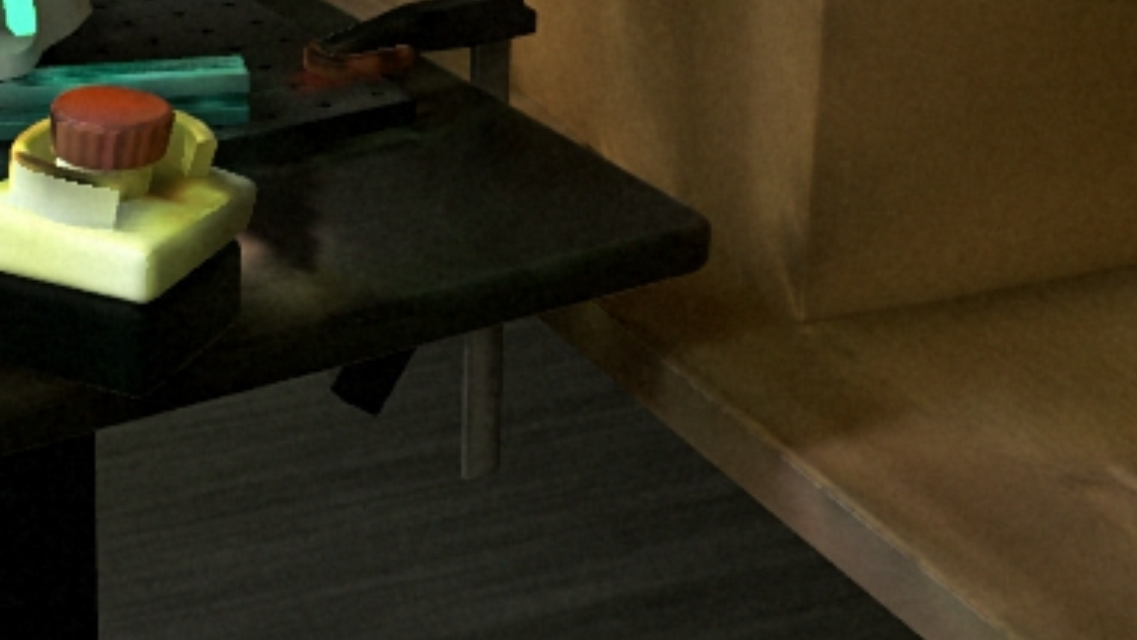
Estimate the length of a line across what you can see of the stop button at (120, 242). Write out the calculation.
Physical size ≈ 10.3 cm
Edges: (102, 389), (140, 92)
Size in pixels = √((140 - 102)² + (389 - 92)²) = 299 px
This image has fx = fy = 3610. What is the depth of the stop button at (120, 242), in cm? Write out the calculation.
Depth = focal length · physical size / size in pixels = 3610 · 10.3 / 299 = 124.4 cm
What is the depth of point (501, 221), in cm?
141.0
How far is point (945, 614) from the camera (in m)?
1.33
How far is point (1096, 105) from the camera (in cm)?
156.0
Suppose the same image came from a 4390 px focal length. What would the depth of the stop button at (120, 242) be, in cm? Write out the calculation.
Depth = focal length · physical size / size in pixels = 4390 · 10.3 / 299 = 151.2 cm
